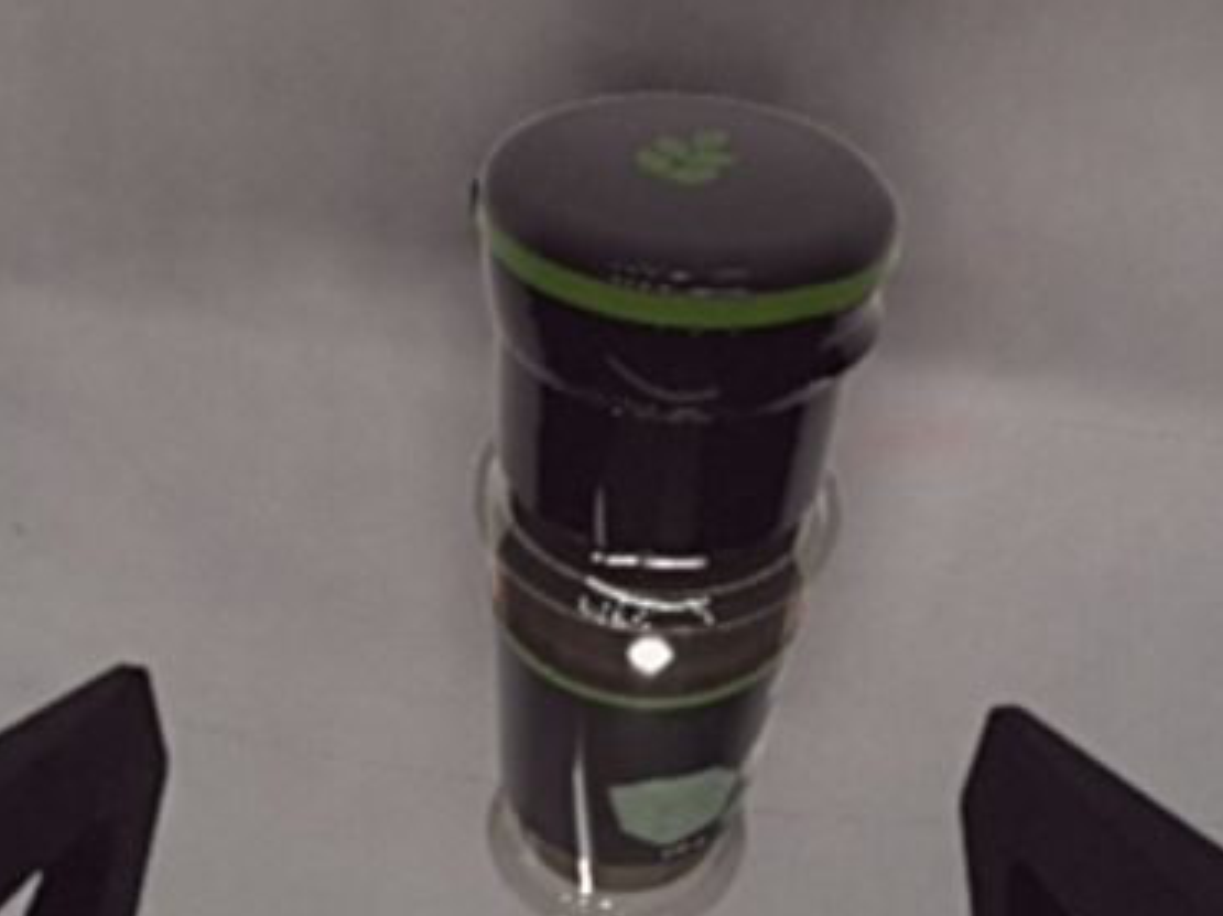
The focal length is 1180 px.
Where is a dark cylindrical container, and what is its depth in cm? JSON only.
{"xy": [619, 391], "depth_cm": 10.2}
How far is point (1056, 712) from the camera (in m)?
0.176
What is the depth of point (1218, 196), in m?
0.130
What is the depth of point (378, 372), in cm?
15.3
